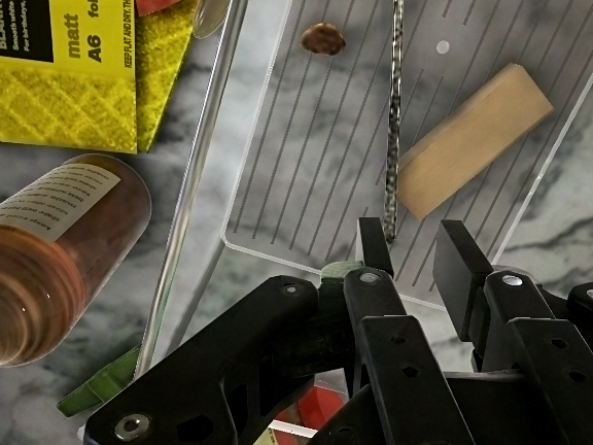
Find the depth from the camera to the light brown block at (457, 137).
224 mm
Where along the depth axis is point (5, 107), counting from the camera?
239 mm
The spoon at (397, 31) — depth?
210 mm
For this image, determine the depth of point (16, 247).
163 mm
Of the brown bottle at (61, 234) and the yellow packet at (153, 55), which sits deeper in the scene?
the yellow packet
